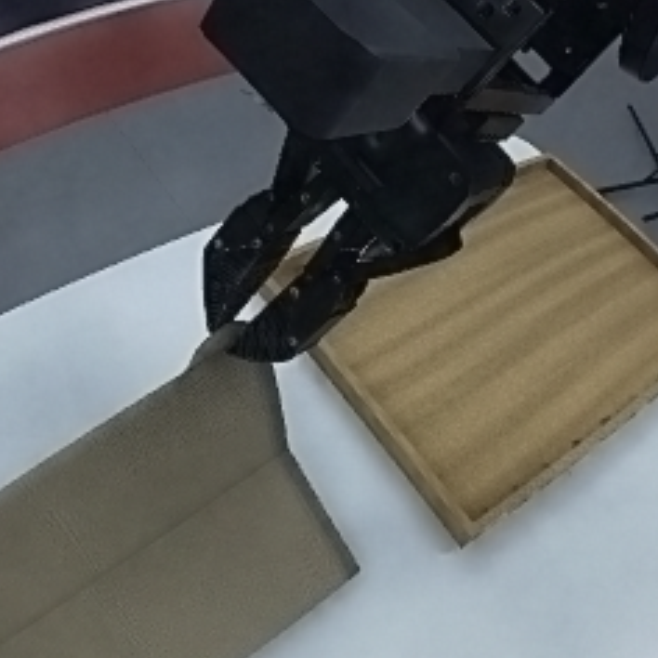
camera range to the wooden tray at (352, 391): 52 cm
real distance the brown towel at (104, 595) to the wooden tray at (352, 391): 25 cm
lens-to-surface at (241, 441) distance: 40 cm
the brown towel at (104, 595) depth (from camera): 36 cm
est. distance the surface at (547, 578) to the surface at (561, 349): 22 cm
